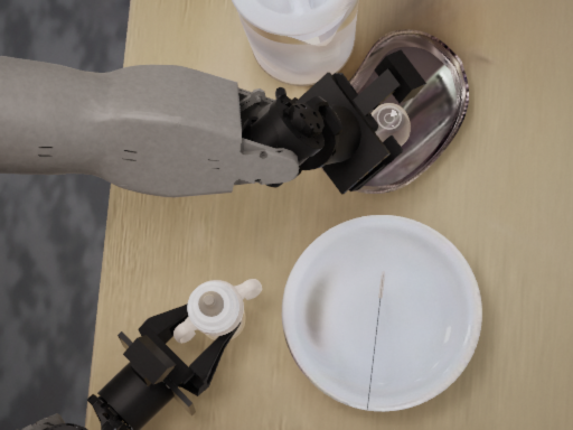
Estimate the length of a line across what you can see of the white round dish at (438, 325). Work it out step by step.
Actual size ≈ 20.2 cm
Edges: (282, 312), (482, 312)
Apparent size = 482 − 282 = 200 px
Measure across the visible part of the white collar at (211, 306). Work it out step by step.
Actual size ≈ 5.1 cm
Edges: (194, 289), (231, 325)
Apparent size = √((231 − 194)² + (325 − 289)²) = 52 px
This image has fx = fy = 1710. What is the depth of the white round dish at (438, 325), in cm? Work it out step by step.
Depth = focal length × actual size / apparent size = 1710 × 20.2 / 200 = 172.7 cm
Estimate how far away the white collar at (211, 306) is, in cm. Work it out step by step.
Depth = focal length × actual size / apparent size = 1710 × 5.1 / 52 = 167.7 cm
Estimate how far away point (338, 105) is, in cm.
167.3
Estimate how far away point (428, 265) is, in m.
1.771
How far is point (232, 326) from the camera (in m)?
1.701
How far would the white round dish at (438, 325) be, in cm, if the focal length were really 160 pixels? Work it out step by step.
Depth = focal length × actual size / apparent size = 160 × 20.2 / 200 = 16.2 cm
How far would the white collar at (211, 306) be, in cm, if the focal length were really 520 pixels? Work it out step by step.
Depth = focal length × actual size / apparent size = 520 × 5.1 / 52 = 51.0 cm
